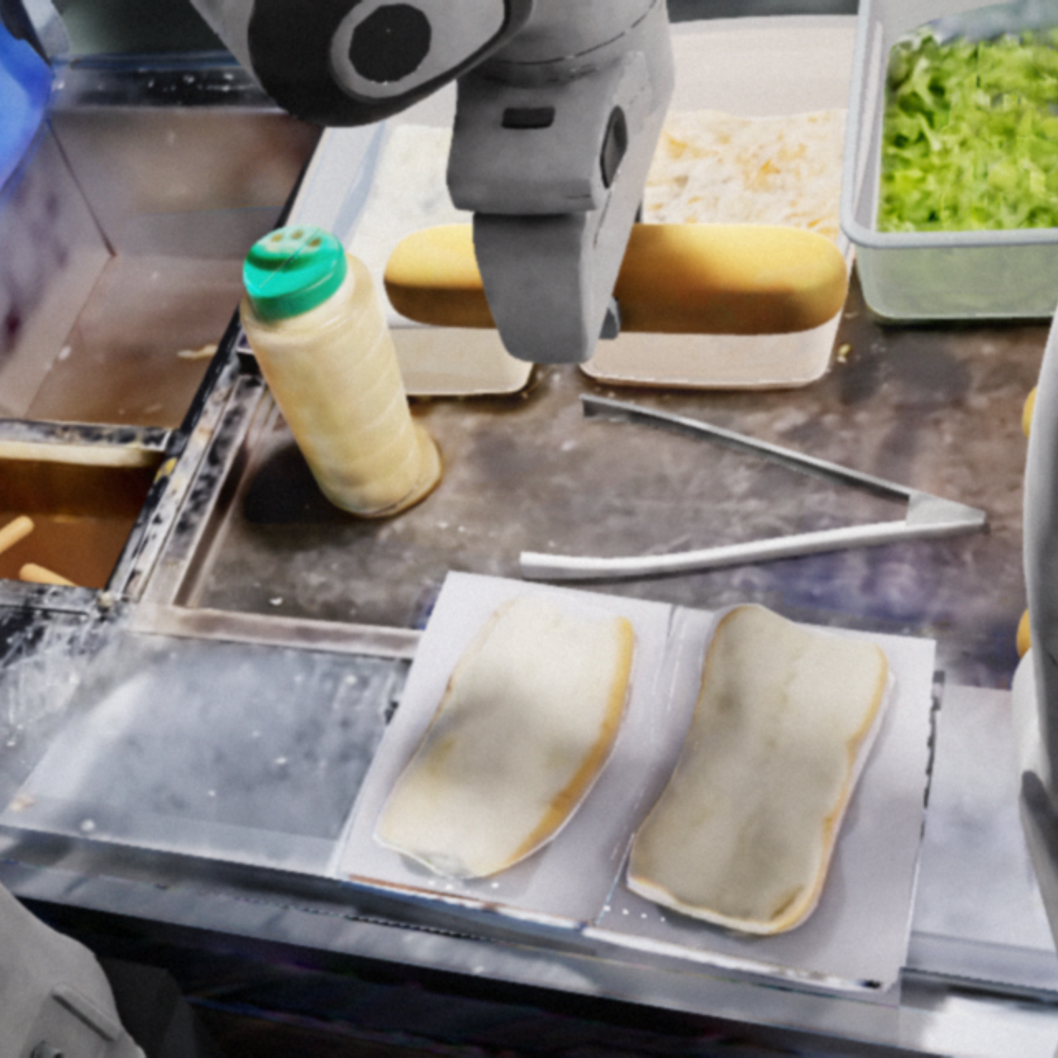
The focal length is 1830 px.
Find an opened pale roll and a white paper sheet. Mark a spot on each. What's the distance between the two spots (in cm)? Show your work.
Opened pale roll: pixel (488, 738), depth: about 106.0 cm
White paper sheet: pixel (552, 881), depth: about 100.5 cm
Gap in the image plane: about 7.9 cm
Depth gap = 106.0 - 100.5 = 5.5 cm
Total distance = sqrt(gap in the image plane^2 + depth gap^2) = sqrt(7.9^2 + 5.5^2) = 9.6 cm
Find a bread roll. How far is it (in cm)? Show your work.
Pixel: (721, 271)
Edges: (729, 223), (729, 335)
Size in pixels = 335 - 223 = 112 px
Actual size: about 5.1 cm
Distance from the camera = focal length * actual size / size in pixels = 1830 * 5.1 / 112 = 83.3 cm
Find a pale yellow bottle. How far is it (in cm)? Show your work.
Pixel: (352, 405)
Edges: (281, 412), (398, 367)
Size in pixels = sqrt((398 - 281)^2 + (412 - 367)^2) = 125 px
Actual size: about 8.1 cm
Distance from the camera = focal length * actual size / size in pixels = 1830 * 8.1 / 125 = 118.6 cm
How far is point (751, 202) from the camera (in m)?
1.33
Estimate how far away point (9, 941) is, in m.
0.95
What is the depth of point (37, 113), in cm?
162.2
